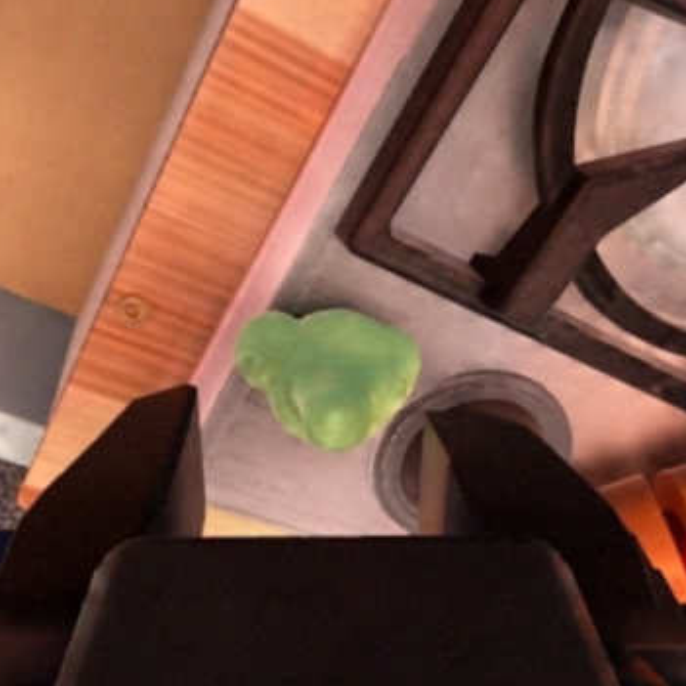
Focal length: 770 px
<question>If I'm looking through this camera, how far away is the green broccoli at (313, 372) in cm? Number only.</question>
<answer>13.6</answer>
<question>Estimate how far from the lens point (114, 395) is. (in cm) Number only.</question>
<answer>17.5</answer>
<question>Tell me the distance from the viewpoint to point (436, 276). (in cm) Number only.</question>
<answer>15.1</answer>
